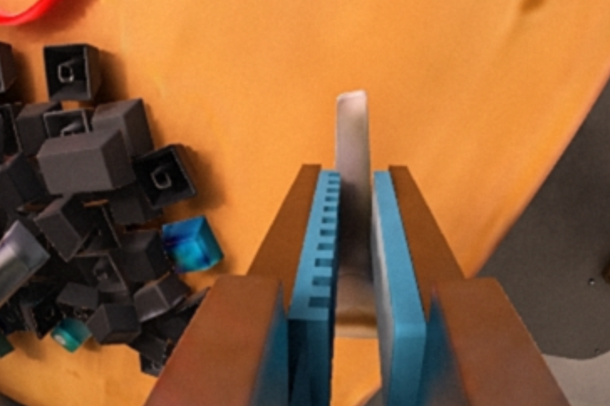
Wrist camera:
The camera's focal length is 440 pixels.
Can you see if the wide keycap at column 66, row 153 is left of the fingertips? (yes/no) Yes.
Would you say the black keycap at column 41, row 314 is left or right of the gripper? Left!
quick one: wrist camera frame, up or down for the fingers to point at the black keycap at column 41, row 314 Down, in the camera frame.
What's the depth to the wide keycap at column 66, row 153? 0.112m, roughly.
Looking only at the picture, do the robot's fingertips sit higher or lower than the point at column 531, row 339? The robot's fingertips are higher in the picture.
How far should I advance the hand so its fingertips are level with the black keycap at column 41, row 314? Estimated 0.034m.
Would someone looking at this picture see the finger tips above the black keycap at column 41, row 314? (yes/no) Yes.
